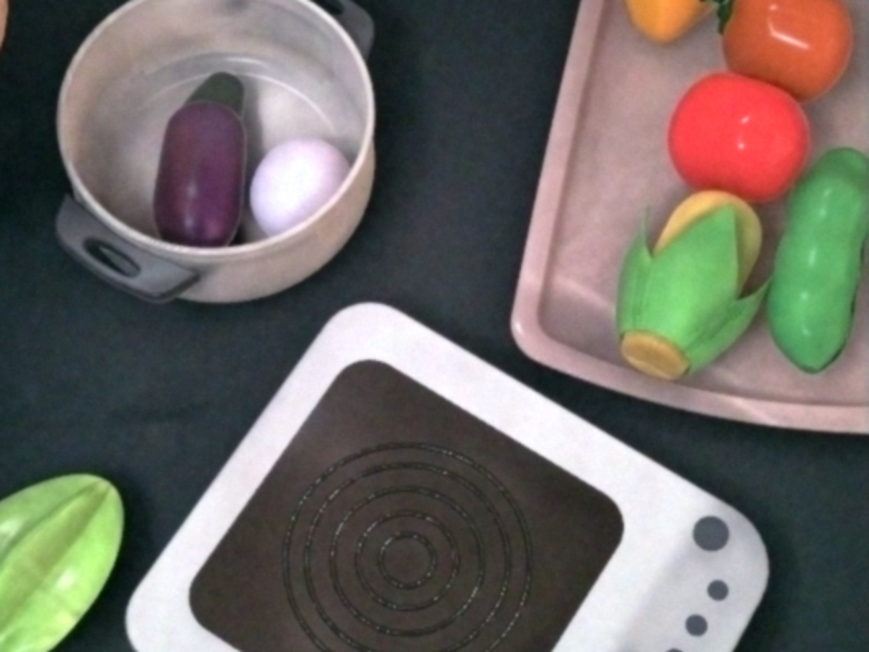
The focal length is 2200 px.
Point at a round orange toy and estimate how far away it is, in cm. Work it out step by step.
Pixel: (799, 25)
Edges: (720, 4), (847, 62)
Size in pixels = sqrt((847 - 720)**2 + (62 - 4)**2) = 140 px
Real size ~ 5.3 cm
Distance = focal length * real size / size in pixels = 2200 * 5.3 / 140 = 83.3 cm
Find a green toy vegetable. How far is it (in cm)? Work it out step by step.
Pixel: (822, 237)
Edges: (777, 251), (862, 266)
Size in pixels = sqrt((862 - 777)**2 + (266 - 251)**2) = 86 px
Real size ~ 3.1 cm
Distance = focal length * real size / size in pixels = 2200 * 3.1 / 86 = 79.3 cm
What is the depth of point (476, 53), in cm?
85.6
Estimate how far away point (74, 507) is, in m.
0.738
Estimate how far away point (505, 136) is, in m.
0.840
